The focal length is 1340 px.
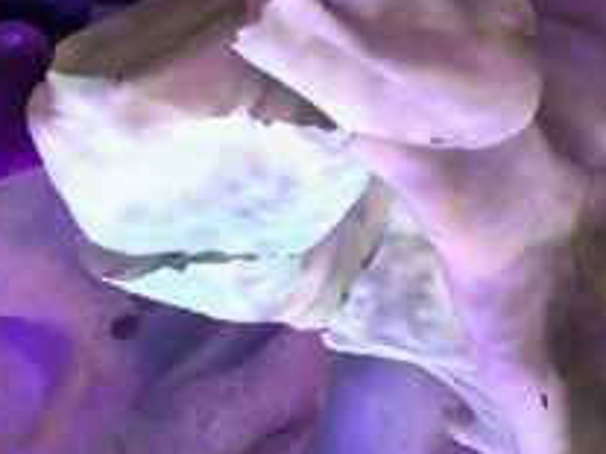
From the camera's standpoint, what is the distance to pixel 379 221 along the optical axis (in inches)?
12.01

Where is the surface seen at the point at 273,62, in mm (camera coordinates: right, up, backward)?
(-4, 25, -206)

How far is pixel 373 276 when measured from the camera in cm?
31.9

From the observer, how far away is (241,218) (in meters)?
0.24

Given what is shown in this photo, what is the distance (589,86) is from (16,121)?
10.4cm

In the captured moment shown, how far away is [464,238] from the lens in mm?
217

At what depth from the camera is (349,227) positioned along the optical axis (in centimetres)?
29.6

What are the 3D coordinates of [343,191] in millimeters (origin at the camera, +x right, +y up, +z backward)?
(7, 6, -227)

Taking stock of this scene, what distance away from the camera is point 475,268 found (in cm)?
22.5

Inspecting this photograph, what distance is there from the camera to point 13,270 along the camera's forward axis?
0.61 metres

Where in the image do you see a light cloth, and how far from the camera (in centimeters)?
(443, 60), 20.0 centimeters

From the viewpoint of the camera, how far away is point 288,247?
0.25 m
